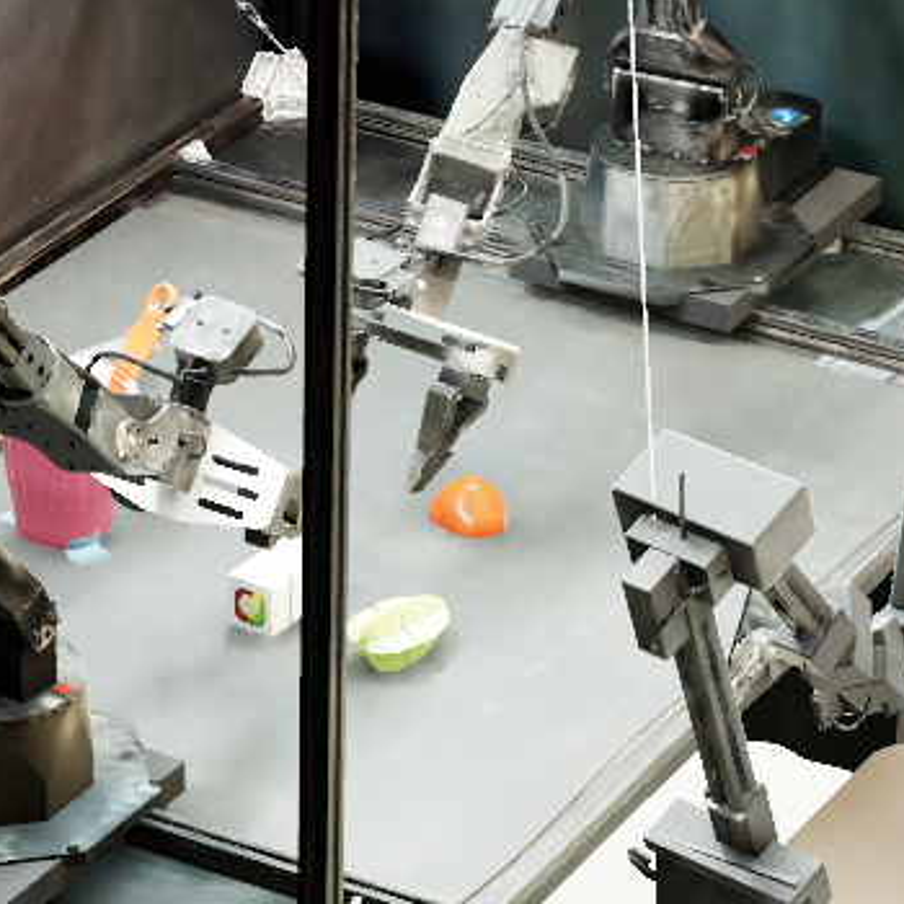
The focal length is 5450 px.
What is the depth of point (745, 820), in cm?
308.4
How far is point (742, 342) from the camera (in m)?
4.06
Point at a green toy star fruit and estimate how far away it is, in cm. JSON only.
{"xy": [378, 636], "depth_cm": 358.8}
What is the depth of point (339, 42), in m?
2.90
